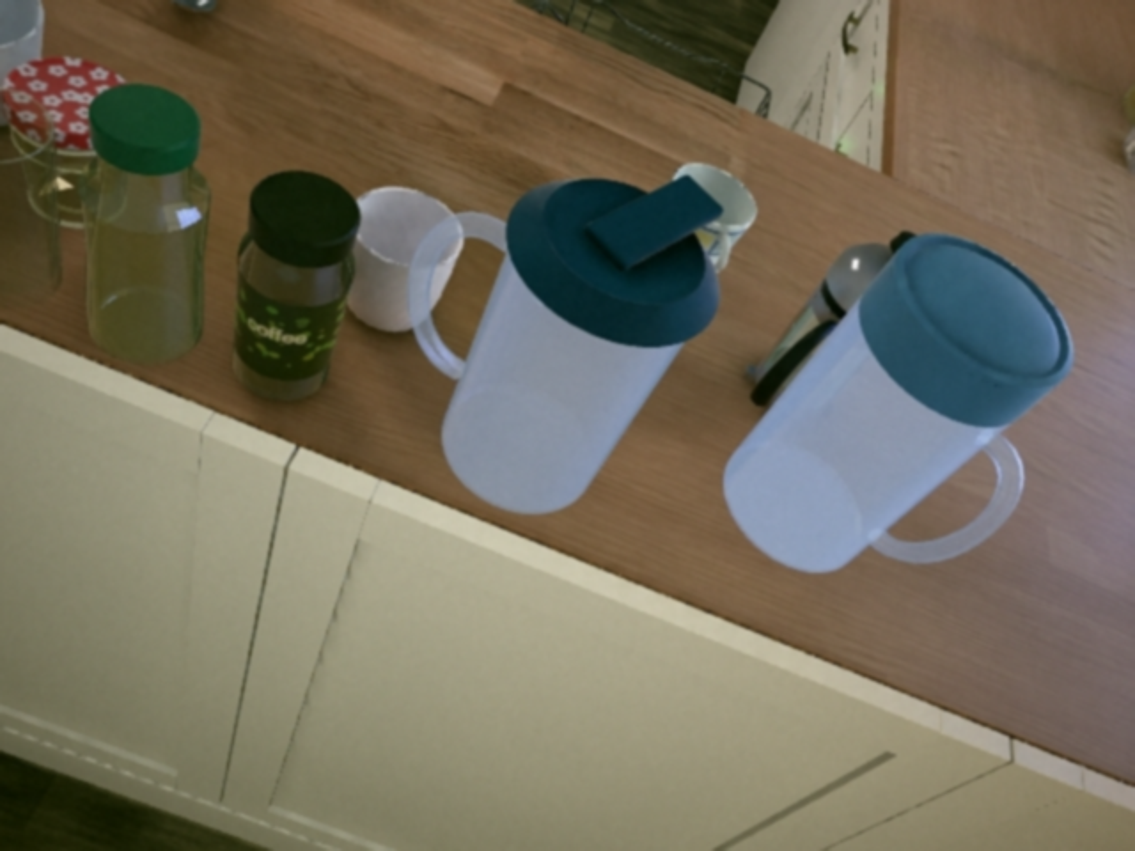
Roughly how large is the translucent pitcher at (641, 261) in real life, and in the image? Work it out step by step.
Actual size ~ 11.8 cm
Edge pixels: (512, 261), (711, 261)
Apparent size = 711 - 512 = 199 px
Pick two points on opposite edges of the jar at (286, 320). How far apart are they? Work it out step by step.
Actual size ~ 6.6 cm
Edge pixels: (234, 310), (338, 331)
Apparent size = sqrt((338 - 234)**2 + (331 - 310)**2) = 106 px
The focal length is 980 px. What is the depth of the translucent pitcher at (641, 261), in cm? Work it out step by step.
Distance = focal length * actual size / apparent size = 980 * 11.8 / 199 = 58.1 cm
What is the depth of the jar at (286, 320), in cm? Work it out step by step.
Distance = focal length * actual size / apparent size = 980 * 6.6 / 106 = 61.0 cm
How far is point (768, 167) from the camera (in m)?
1.045
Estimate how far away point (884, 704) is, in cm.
69.0
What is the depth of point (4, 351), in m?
0.625
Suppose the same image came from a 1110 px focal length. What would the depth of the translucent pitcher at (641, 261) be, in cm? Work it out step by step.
Distance = focal length * actual size / apparent size = 1110 * 11.8 / 199 = 65.8 cm
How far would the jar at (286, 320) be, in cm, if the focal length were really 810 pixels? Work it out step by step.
Distance = focal length * actual size / apparent size = 810 * 6.6 / 106 = 50.4 cm
